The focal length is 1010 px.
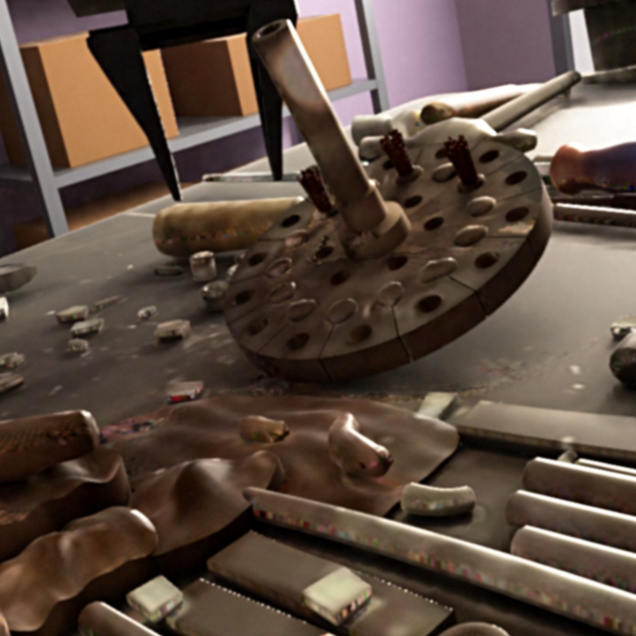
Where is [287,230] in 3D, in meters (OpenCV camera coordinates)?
(-0.013, -0.037, 0.430)

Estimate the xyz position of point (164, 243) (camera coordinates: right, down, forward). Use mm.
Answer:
(-80, -39, 533)

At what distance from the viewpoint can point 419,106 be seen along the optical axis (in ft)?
2.95

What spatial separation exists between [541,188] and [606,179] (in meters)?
0.14

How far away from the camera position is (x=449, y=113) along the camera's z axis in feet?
2.09

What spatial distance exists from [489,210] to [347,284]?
0.06 meters

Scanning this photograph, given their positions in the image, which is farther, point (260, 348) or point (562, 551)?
point (260, 348)

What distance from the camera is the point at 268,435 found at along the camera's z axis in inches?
12.15

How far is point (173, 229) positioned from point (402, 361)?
224 millimetres

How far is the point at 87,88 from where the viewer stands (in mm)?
2322

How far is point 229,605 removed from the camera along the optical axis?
240 millimetres

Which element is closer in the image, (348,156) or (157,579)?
(157,579)

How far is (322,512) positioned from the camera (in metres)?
0.26

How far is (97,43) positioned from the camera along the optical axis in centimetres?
41.6

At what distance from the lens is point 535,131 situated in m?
0.70

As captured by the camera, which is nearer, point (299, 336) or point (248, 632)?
point (248, 632)

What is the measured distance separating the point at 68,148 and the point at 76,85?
14.3cm
